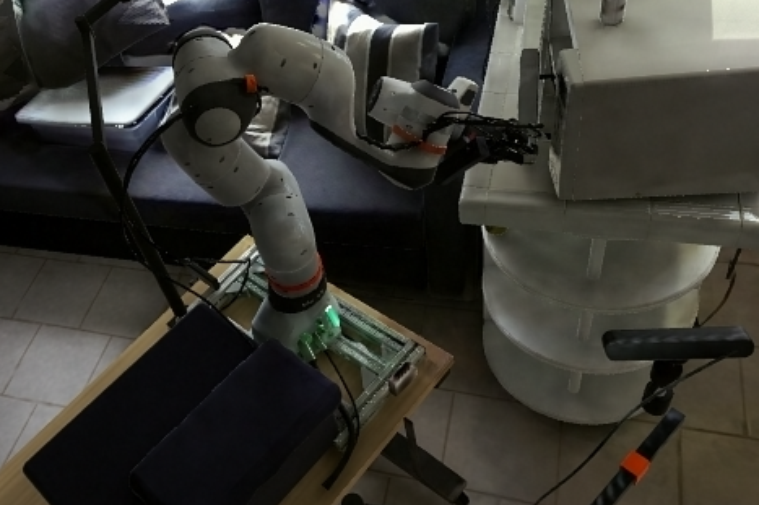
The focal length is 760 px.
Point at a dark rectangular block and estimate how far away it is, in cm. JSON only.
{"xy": [254, 429], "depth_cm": 134.3}
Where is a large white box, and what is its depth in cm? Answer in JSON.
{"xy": [706, 51], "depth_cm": 128.2}
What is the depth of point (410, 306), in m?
2.56
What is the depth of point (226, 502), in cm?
127.0
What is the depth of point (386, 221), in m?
2.28
